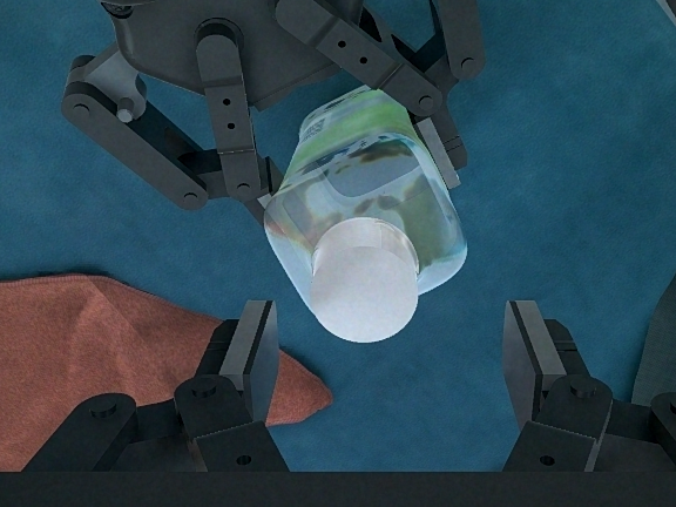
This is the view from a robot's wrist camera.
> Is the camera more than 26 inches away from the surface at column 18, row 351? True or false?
false
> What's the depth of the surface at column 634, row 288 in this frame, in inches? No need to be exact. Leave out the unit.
15
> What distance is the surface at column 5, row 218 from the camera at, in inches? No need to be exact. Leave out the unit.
15
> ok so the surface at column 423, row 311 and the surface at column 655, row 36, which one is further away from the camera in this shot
surface at column 423, row 311
